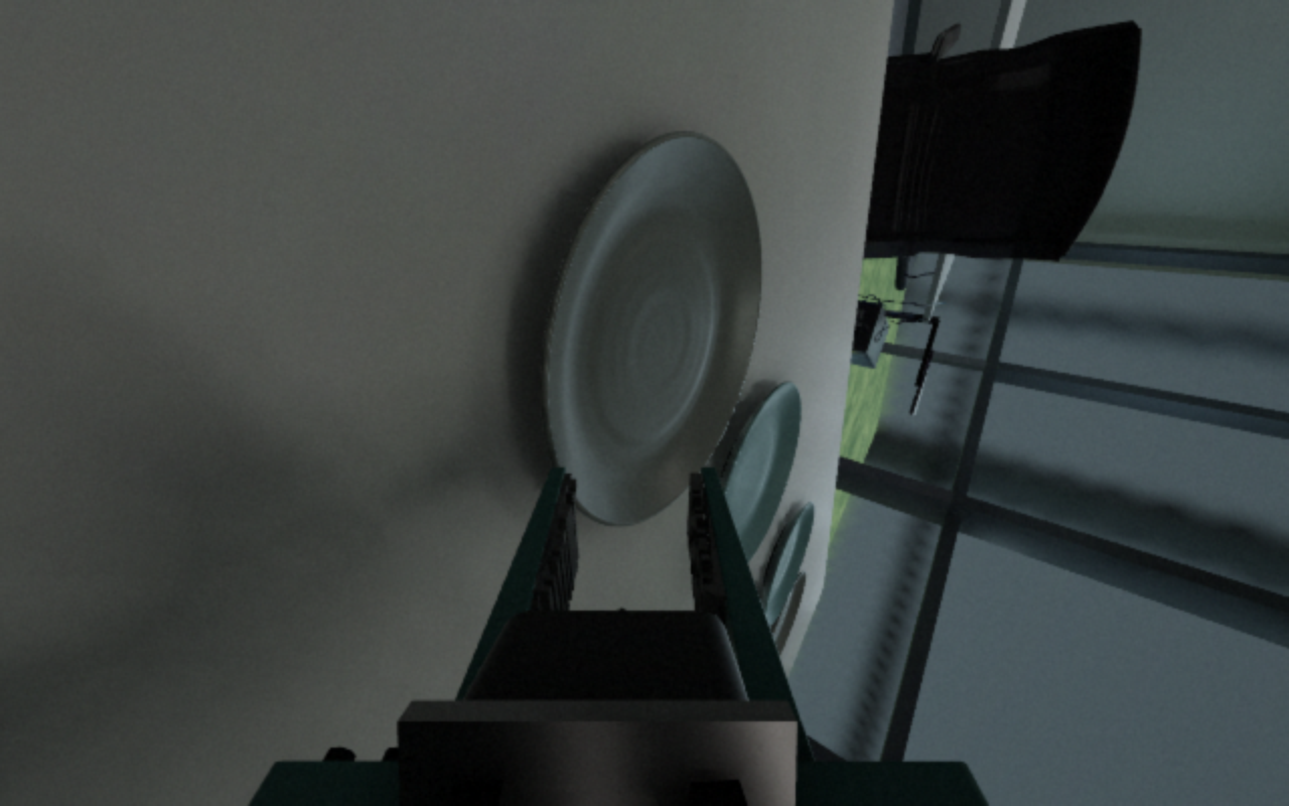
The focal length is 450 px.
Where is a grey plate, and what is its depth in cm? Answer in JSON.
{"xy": [695, 277], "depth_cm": 23.7}
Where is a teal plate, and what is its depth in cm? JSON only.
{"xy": [798, 541], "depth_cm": 70.0}
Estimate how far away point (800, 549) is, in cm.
70.8
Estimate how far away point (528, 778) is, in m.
0.031
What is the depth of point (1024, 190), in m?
1.090
